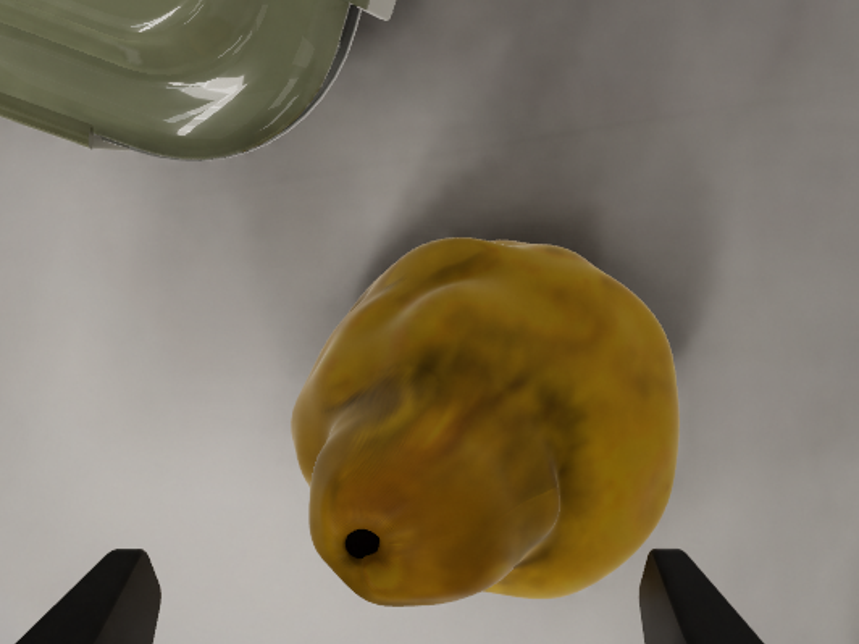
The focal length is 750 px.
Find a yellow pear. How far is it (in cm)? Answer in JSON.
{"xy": [419, 409], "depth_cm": 10.3}
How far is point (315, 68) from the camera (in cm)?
10.2
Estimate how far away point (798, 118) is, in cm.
15.5
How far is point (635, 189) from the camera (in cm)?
16.0
